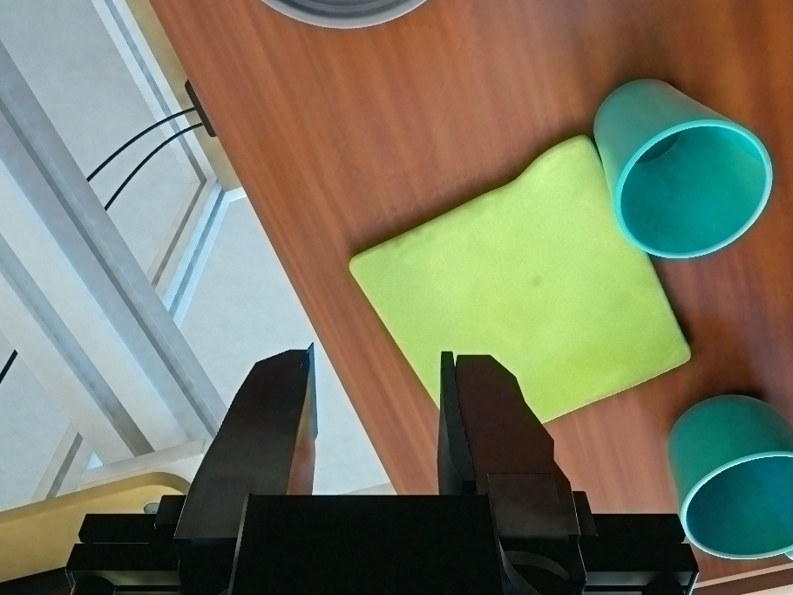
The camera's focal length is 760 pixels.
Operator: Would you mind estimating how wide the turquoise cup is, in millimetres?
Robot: 57
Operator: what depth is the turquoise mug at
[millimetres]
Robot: 273
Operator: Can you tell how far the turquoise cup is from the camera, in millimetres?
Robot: 243
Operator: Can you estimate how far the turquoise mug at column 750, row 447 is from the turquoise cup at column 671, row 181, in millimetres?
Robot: 105
